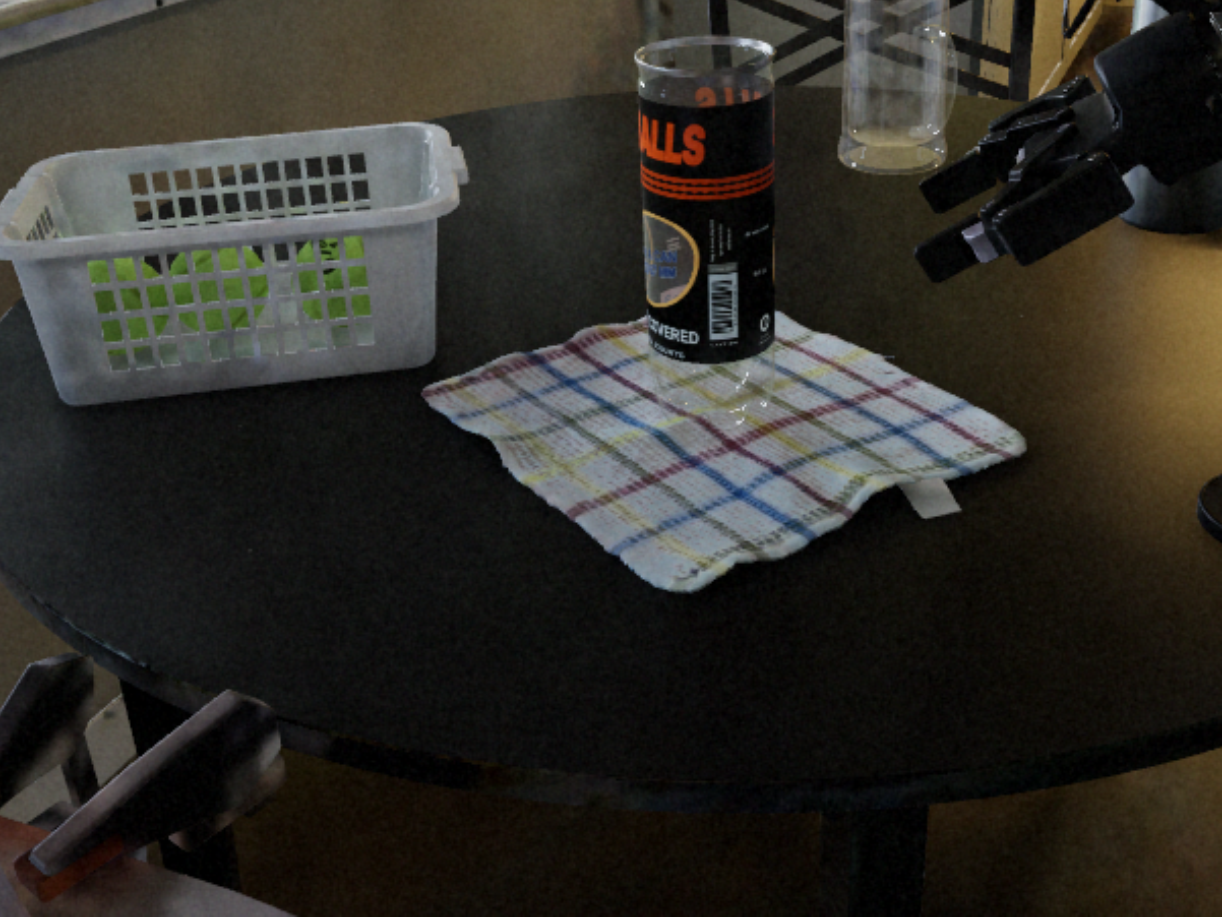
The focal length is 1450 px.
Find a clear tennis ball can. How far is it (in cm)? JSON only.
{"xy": [702, 137], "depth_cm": 75.2}
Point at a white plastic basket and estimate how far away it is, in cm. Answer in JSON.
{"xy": [100, 220], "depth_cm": 102.7}
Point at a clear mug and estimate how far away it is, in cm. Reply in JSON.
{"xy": [922, 88], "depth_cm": 122.4}
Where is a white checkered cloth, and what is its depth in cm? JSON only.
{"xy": [812, 452], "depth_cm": 80.9}
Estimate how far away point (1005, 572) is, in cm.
70.4
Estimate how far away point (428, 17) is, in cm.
213.3
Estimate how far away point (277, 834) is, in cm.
162.0
